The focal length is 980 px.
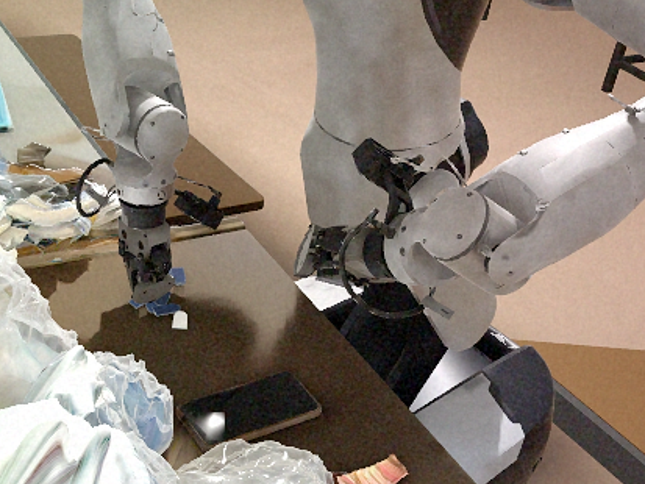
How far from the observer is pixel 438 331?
1754mm

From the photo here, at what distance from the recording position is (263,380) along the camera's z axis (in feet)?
4.04

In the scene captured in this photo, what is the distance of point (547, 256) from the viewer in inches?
35.93

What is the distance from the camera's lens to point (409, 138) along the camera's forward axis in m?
1.40

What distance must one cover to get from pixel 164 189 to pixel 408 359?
739 millimetres

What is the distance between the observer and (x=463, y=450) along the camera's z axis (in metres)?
1.73

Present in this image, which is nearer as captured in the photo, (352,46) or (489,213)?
(489,213)

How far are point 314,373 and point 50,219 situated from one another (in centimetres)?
42.1

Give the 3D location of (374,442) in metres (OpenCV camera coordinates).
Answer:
(0.062, 0.241, 1.183)

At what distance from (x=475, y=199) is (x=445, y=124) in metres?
0.53

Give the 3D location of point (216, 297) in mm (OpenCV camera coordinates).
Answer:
(-150, 78, 1378)

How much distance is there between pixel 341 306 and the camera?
6.564ft

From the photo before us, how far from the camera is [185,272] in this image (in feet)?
4.65

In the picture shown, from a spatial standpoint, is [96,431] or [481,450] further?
[481,450]

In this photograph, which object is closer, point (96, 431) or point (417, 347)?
point (96, 431)

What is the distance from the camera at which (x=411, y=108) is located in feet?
4.49

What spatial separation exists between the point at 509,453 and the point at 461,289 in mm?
327
